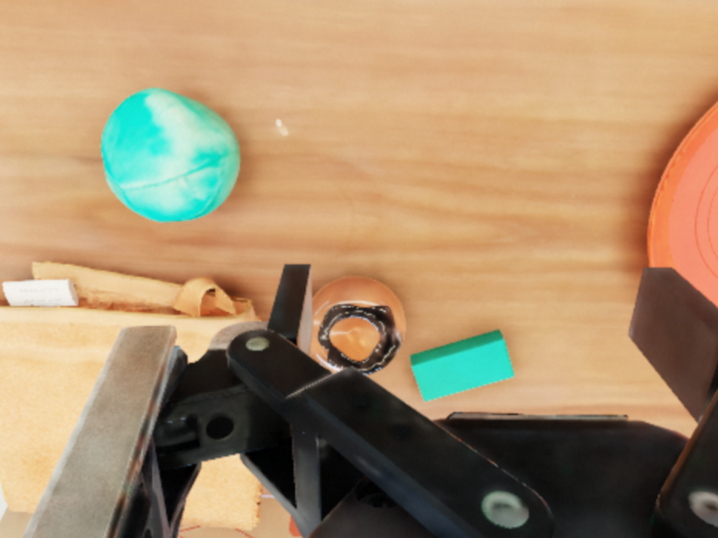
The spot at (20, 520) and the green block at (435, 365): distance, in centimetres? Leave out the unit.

33.6

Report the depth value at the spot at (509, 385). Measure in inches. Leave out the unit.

15.5

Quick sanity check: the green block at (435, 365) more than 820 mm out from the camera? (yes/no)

No

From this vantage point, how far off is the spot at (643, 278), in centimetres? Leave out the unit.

15.4

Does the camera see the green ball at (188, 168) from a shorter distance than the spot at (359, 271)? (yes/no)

Yes

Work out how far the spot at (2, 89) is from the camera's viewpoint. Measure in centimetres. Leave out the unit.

31.4

